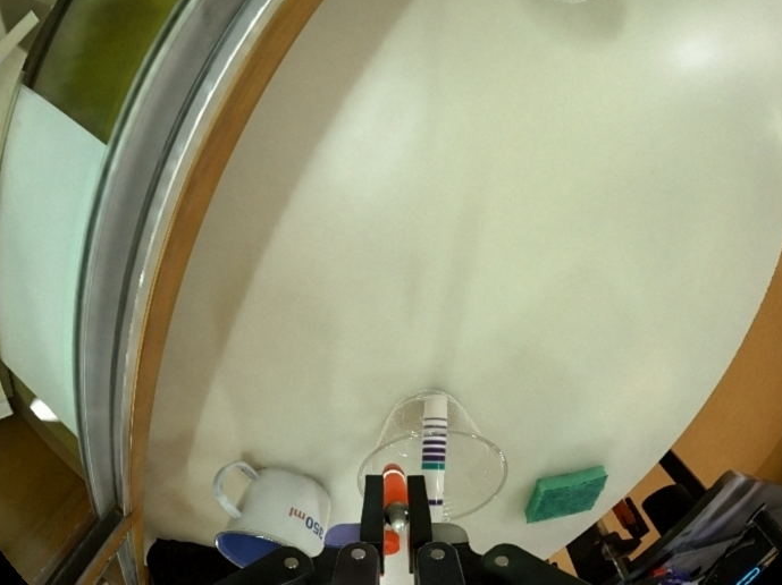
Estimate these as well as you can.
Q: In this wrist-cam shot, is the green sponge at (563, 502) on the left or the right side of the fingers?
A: right
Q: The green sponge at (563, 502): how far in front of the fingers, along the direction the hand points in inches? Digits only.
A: 5.0
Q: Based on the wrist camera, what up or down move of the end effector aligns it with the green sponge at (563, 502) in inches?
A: 6.4 down
